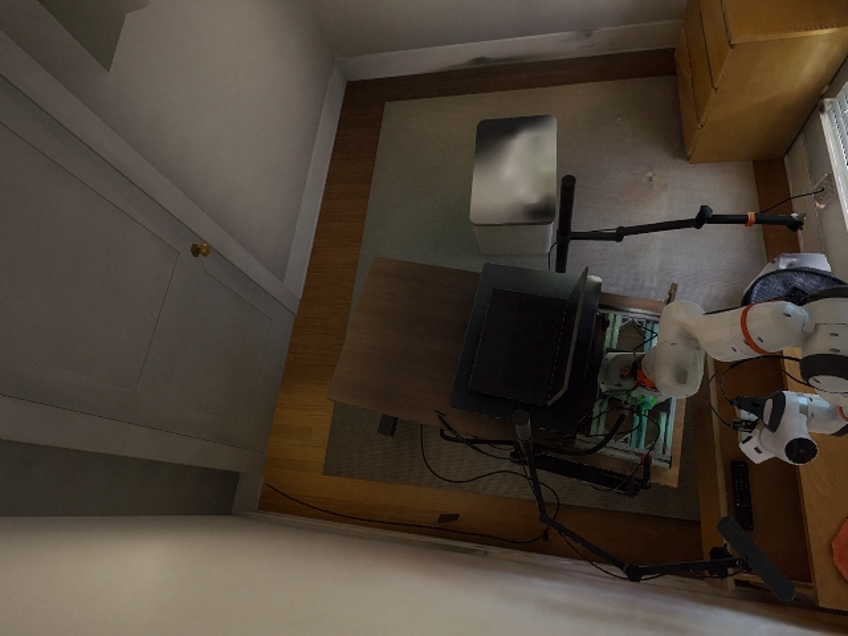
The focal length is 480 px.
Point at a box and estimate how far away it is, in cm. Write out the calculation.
Location: (513, 200)
Endpoints: (512, 118), (512, 254)
Size in the image = 254 - 118 = 136 px
Real size: about 71.4 cm
Distance = focal length * real size / size in the image = 480 * 71.4 / 136 = 252.0 cm
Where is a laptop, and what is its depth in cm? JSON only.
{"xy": [525, 361], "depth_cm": 148.9}
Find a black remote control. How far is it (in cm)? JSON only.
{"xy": [742, 468], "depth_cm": 158.0}
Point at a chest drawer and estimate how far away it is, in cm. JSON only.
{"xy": [694, 127], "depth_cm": 246.7}
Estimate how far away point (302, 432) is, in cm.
256.3
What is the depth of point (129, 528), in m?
1.440
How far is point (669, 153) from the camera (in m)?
2.699
